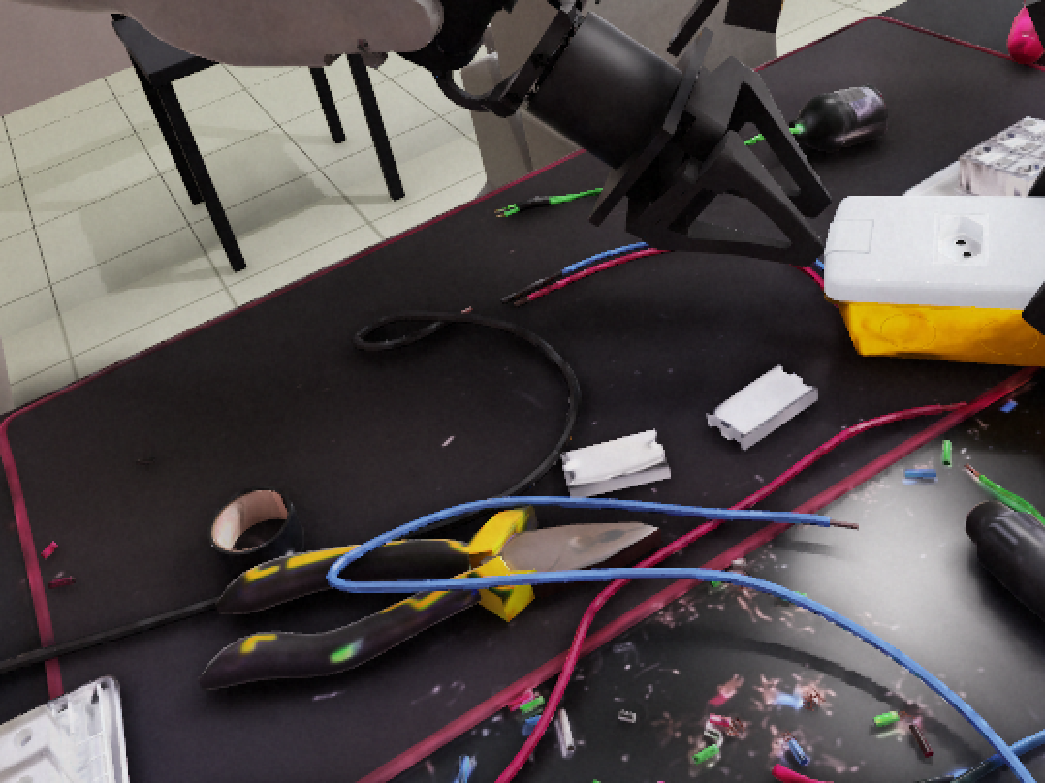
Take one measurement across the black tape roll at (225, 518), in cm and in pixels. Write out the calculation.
True span ≈ 4.0 cm
Edges: (212, 546), (294, 511)
Apparent span = √((294 − 212)² + (546 − 511)²) = 89 px
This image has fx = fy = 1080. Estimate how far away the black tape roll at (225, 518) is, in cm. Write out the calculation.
Distance = focal length × true span / apparent span = 1080 × 4.0 / 89 = 48.5 cm
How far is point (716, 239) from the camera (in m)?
0.514
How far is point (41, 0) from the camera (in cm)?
58.2
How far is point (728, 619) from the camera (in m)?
0.431
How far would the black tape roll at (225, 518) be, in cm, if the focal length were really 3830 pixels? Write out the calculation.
Distance = focal length × true span / apparent span = 3830 × 4.0 / 89 = 172.1 cm
